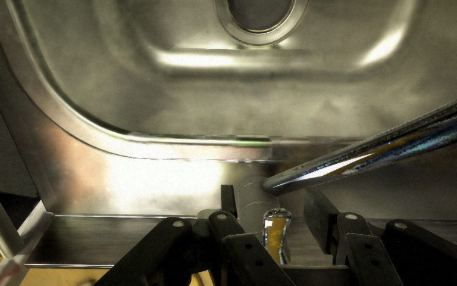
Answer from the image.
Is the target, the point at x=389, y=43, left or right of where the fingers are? right
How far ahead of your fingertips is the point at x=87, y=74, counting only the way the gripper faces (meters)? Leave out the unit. 0.150
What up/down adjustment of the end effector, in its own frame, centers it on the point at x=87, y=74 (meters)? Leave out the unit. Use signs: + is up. 0.077
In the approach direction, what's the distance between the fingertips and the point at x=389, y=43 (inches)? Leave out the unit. 8.7
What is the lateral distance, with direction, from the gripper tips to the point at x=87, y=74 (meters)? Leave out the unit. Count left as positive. 0.165
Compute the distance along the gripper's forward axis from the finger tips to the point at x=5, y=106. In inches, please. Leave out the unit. 4.5
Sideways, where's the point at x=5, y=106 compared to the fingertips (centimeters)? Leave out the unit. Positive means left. 22.8
